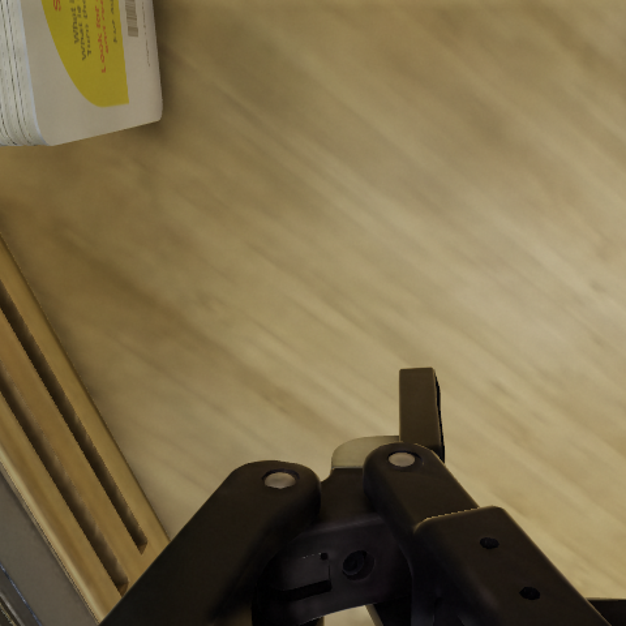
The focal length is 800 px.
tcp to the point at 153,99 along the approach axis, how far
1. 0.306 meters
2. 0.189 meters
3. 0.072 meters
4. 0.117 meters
4
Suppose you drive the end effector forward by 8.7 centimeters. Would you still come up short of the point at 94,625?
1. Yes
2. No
2
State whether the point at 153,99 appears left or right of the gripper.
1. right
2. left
2
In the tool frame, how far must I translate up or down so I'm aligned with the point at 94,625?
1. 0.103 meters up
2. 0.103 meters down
2
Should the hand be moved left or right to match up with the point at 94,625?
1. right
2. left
2
